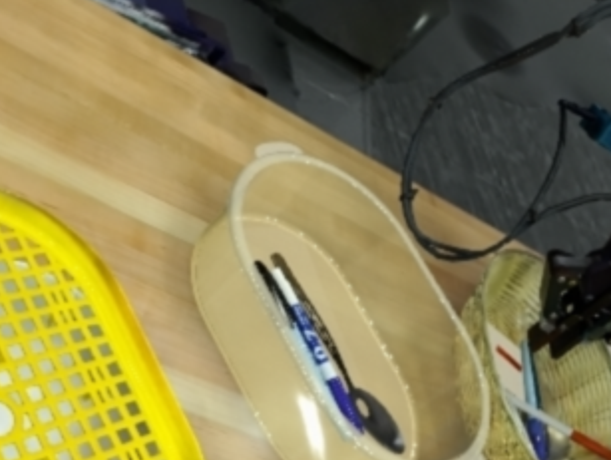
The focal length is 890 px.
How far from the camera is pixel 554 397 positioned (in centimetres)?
78.3

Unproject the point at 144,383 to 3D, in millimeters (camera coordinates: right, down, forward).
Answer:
(-79, 75, 446)

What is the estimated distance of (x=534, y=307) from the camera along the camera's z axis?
0.817 meters

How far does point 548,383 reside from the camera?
792mm

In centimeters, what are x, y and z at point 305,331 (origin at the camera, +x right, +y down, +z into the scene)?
(0.0, 7.2, 64.0)

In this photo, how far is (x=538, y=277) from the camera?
812mm

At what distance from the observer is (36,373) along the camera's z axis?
41.5 centimetres

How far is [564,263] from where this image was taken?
68.6 centimetres

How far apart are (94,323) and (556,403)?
47.5 centimetres

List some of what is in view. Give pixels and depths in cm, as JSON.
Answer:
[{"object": "translucent plastic tub", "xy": [379, 335], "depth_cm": 70.2}, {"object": "dark metal utensil", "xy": [393, 437], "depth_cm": 63.7}]

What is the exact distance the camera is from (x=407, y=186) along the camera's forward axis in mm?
673

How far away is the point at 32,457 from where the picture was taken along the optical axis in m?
0.392
